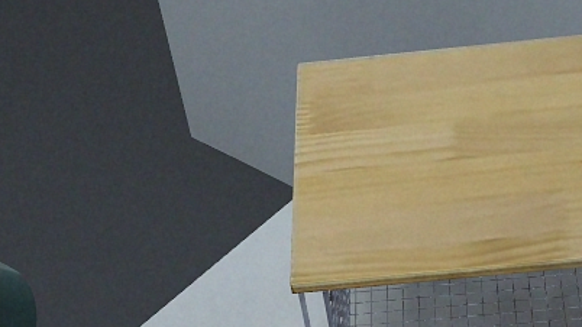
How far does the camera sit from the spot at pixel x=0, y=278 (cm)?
Around 49 cm.
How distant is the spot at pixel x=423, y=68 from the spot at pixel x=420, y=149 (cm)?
Around 10 cm.
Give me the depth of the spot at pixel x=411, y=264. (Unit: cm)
Around 119 cm.
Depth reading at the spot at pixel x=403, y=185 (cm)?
Around 125 cm.
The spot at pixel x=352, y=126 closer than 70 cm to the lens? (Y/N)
N.
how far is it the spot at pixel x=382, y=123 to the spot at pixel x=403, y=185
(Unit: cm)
Around 8 cm.
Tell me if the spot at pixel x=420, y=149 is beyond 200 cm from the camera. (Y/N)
N.
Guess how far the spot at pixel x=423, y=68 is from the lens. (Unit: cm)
Around 136 cm.
